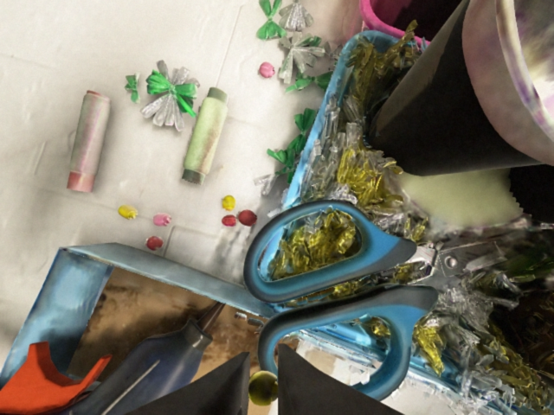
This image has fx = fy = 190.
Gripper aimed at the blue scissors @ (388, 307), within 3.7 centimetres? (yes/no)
no
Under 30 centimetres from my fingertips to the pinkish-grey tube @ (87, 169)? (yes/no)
yes
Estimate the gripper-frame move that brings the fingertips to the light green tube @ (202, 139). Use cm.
4.1 to the left, then 10.2 up, then 4.1 forward
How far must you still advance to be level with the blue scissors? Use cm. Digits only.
2.8
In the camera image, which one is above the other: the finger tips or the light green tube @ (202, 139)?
the light green tube @ (202, 139)
